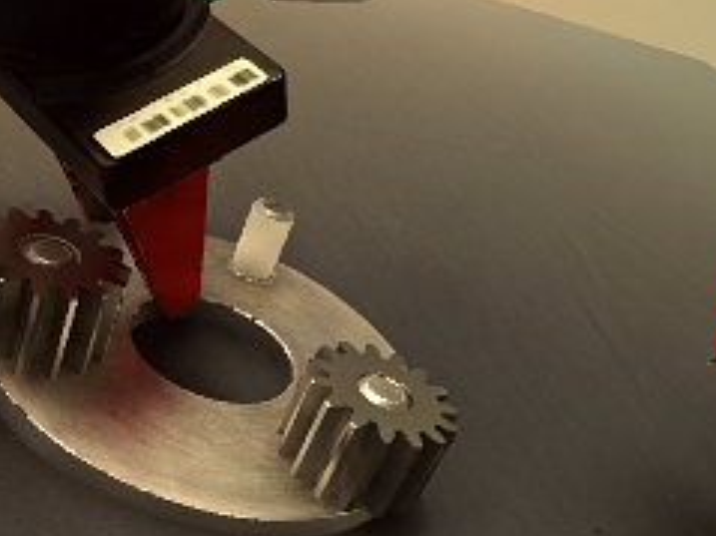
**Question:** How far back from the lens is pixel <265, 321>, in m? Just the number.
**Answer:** 0.294

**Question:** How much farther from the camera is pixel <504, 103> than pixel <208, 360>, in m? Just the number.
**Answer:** 0.422

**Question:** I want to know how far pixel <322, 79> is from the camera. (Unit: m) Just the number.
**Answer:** 0.574

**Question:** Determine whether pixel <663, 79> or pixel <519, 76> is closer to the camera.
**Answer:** pixel <519, 76>

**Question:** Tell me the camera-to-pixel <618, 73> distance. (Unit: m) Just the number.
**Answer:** 0.991

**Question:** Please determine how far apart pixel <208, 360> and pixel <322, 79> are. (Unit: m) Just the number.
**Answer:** 0.329

